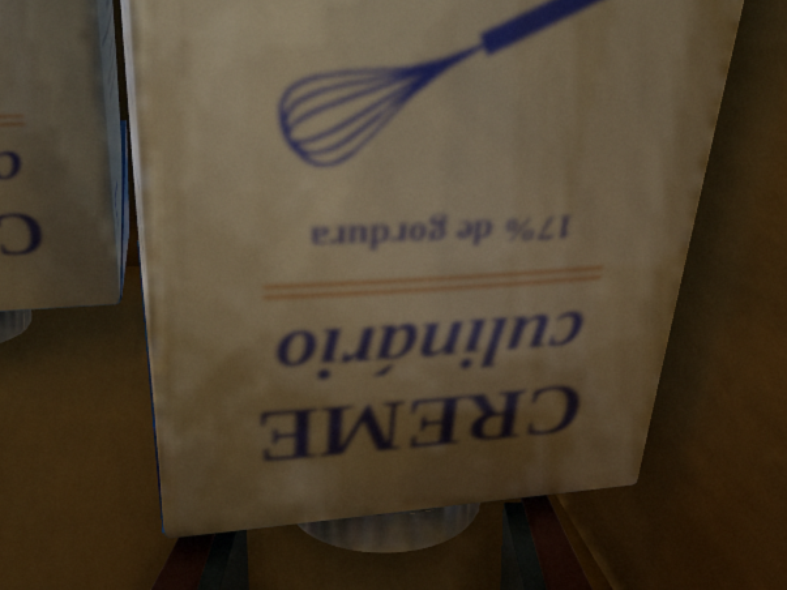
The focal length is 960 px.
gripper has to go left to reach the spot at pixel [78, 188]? Yep
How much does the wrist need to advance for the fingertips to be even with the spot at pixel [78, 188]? 39 mm
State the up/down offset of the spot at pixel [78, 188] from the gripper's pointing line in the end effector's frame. Up by 54 mm
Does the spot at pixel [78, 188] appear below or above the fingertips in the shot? Above
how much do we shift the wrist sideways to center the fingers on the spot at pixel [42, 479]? Left by 66 mm
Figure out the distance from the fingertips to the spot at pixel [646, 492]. 51 mm
